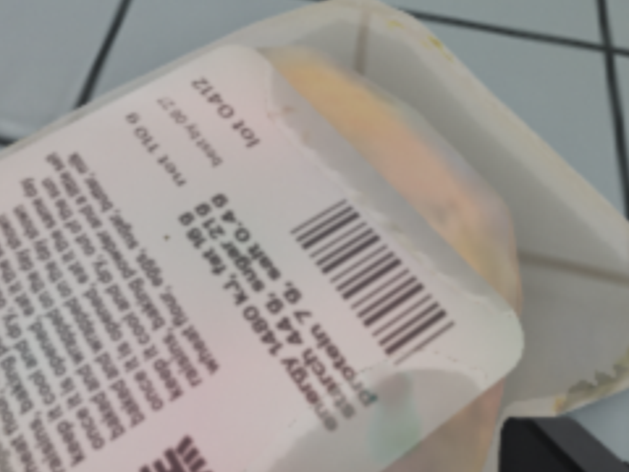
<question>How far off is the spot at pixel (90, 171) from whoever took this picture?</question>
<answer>9.1 centimetres</answer>
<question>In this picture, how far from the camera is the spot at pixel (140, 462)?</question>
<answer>7.6 centimetres</answer>
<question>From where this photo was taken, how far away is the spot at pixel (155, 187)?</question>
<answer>9.1 centimetres</answer>
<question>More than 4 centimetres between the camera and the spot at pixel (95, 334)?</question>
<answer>yes</answer>
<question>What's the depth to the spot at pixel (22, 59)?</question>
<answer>13.4 centimetres</answer>
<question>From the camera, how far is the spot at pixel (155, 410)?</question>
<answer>7.9 centimetres</answer>
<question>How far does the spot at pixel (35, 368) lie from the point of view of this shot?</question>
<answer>7.8 centimetres</answer>
